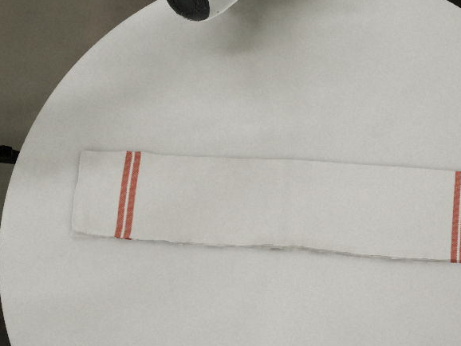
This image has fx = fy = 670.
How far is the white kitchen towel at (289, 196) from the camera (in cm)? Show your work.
Real size ≈ 14.2 cm
Edges: (286, 249), (292, 159)
Apparent size = √((292 - 286)² + (249 - 159)²) = 90 px
Distance from the camera = focal length · real size / apparent size = 670 · 14.2 / 90 = 105.7 cm
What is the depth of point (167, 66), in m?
1.10
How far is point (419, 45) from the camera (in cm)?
109.3
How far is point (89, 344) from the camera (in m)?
0.98
